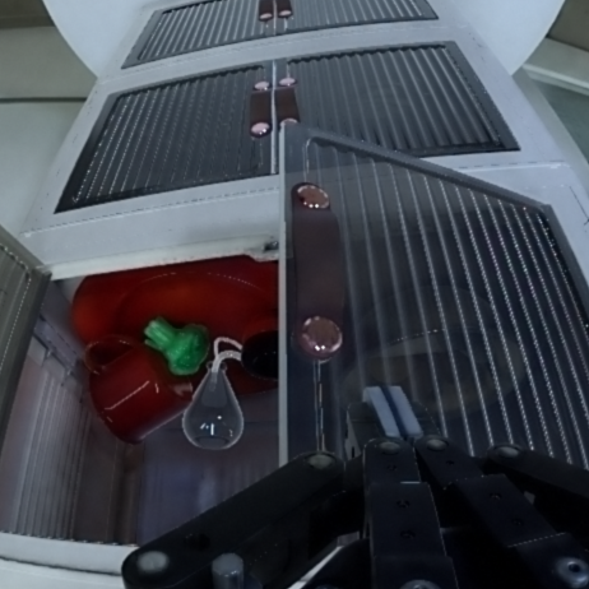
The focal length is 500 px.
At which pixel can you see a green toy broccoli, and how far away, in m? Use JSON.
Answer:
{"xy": [181, 343], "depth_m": 0.444}

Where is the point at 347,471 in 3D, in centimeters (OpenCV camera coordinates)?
(1.3, 4.3, 11.8)

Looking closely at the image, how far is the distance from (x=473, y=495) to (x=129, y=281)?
0.372 meters

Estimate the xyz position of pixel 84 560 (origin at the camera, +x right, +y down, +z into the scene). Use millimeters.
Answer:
(-109, 138, 221)

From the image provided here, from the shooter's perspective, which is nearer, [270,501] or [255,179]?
[270,501]

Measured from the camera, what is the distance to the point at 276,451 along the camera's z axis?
1.755 feet

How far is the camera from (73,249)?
14.38 inches

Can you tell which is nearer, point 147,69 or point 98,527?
point 98,527

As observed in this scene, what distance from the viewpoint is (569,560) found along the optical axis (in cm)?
6.4

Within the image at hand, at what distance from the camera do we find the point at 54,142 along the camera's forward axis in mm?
926

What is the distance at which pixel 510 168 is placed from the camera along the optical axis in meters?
0.345

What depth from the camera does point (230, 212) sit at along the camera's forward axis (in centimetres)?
35.9

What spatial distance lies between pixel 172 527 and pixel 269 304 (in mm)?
269

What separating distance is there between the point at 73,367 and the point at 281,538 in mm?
429

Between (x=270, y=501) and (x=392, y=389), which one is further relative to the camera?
(x=392, y=389)

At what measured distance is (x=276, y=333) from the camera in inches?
17.04

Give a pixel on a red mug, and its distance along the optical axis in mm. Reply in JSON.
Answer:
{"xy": [133, 392], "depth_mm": 435}

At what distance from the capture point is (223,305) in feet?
1.504

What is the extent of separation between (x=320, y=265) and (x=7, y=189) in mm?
862
